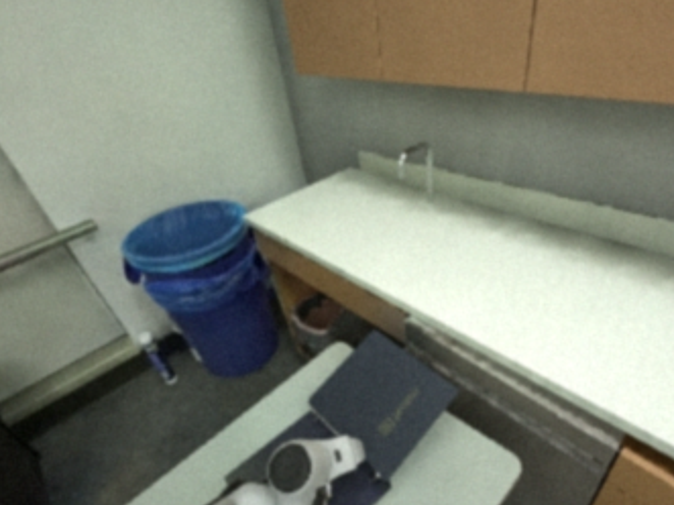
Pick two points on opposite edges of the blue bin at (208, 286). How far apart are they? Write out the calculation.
True span ~ 92.3 cm
Edge pixels: (172, 207), (233, 376)
Span in pixels = sqrt((233 - 172)**2 + (376 - 207)**2) = 180 px
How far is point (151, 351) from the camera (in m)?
1.99
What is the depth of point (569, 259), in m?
1.17
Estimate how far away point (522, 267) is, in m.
1.16
